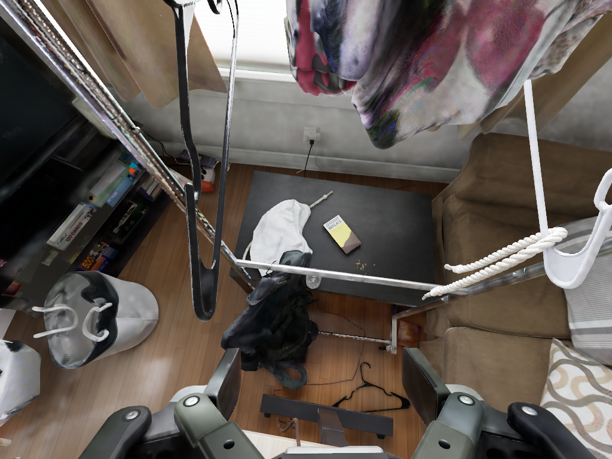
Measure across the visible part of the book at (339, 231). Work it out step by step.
Physical size ≈ 17.5 cm
Opposite edges: (330, 220), (353, 249)
Apparent size = √((353 - 330)² + (249 - 220)²) = 37 px
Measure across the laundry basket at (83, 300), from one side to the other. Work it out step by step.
Physical size ≈ 41.1 cm
Opposite edges: (77, 271), (108, 355)
Apparent size = √((108 - 77)² + (355 - 271)²) = 90 px
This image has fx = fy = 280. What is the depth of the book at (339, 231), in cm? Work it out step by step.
Depth = focal length × physical size / apparent size = 280 × 17.5 / 37 = 132.4 cm
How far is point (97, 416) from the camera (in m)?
1.417
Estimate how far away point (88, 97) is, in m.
0.275
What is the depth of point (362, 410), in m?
1.433
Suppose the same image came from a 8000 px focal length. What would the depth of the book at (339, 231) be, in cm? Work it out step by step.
Depth = focal length × physical size / apparent size = 8000 × 17.5 / 37 = 3783.8 cm
